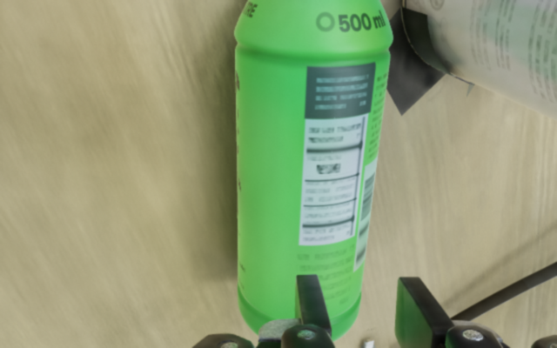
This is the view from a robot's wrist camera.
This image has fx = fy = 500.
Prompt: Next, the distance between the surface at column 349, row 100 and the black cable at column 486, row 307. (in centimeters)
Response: The distance is about 23.2 centimeters.

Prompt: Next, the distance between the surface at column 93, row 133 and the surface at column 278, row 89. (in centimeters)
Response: The distance is about 9.9 centimeters.

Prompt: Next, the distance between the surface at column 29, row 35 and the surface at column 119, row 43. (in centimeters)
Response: The distance is about 3.6 centimeters.

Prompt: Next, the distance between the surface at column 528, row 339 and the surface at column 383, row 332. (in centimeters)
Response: The distance is about 14.8 centimeters.

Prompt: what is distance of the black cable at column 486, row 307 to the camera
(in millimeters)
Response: I'd say 352 millimeters.

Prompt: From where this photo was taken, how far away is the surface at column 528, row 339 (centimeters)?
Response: Roughly 42.2 centimeters from the viewpoint.

